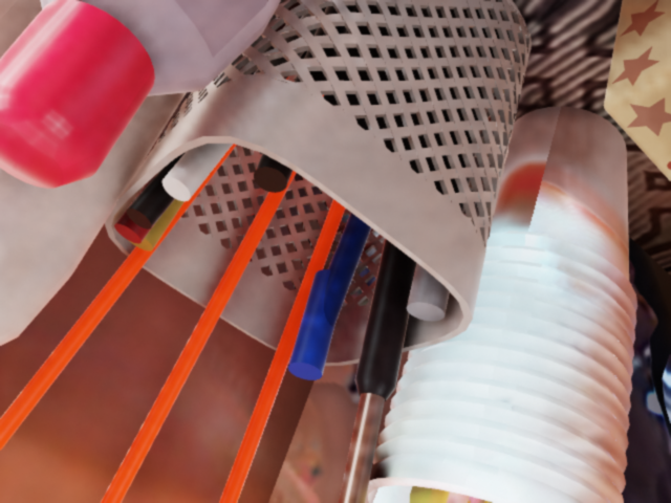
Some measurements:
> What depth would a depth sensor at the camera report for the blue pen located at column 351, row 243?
244 mm.
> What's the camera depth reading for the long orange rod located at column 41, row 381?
200 mm.
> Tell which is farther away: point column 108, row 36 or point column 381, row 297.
Point column 381, row 297.
